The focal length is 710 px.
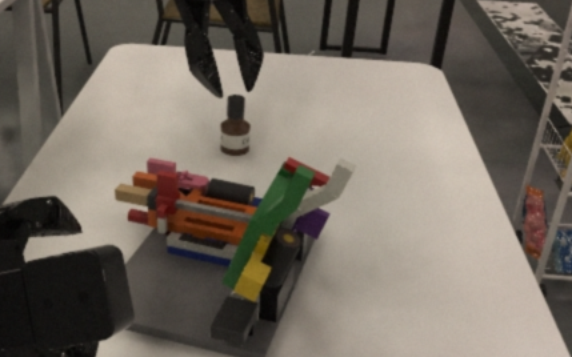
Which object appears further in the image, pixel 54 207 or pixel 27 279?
pixel 54 207

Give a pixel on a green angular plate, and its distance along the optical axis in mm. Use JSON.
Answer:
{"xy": [274, 209], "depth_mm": 554}

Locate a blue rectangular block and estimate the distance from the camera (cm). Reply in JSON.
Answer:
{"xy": [174, 248], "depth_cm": 73.3}

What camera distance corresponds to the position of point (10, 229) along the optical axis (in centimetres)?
49.2

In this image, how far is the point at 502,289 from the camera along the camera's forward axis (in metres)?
0.74

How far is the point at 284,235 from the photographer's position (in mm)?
588

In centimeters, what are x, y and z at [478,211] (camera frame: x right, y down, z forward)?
(23.6, 4.0, 87.1)

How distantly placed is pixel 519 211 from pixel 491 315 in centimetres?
149.3

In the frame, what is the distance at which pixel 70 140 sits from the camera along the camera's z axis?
0.96 metres

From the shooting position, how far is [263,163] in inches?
37.14

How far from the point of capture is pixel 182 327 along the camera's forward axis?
64.4cm

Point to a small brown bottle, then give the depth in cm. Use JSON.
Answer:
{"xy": [234, 101], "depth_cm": 92.5}

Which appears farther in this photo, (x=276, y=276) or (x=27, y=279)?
(x=276, y=276)

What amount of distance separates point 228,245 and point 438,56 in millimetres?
1819

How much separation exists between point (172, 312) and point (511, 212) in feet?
6.24

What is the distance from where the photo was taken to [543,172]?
2.62 metres

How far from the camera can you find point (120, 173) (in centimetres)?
89.7

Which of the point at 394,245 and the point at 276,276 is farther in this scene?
the point at 394,245

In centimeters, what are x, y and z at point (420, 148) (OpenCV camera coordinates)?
(19.2, -4.3, 100.8)

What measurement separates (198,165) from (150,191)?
0.643 ft
